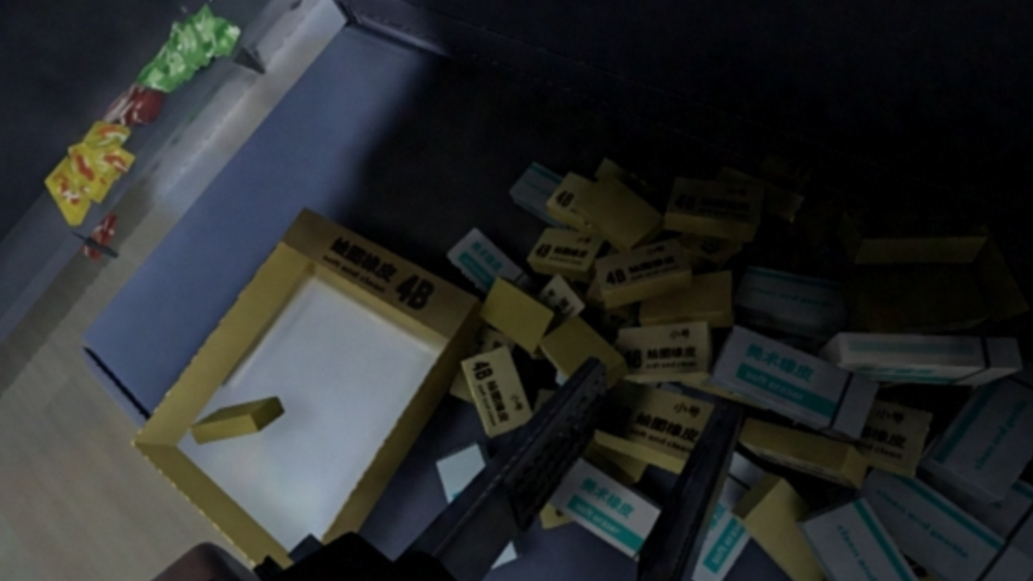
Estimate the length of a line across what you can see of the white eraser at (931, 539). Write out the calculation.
Actual size ~ 2.4 cm
Endpoints: (915, 561), (957, 506)
Apparent size = sqrt((957 - 915)**2 + (561 - 506)**2) = 69 px
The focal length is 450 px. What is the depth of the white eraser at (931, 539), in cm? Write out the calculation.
Depth = focal length * actual size / apparent size = 450 * 2.4 / 69 = 15.7 cm
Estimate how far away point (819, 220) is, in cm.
19.3
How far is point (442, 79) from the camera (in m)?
0.298
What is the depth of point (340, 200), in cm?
28.7
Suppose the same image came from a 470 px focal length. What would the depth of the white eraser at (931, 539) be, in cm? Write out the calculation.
Depth = focal length * actual size / apparent size = 470 * 2.4 / 69 = 16.3 cm
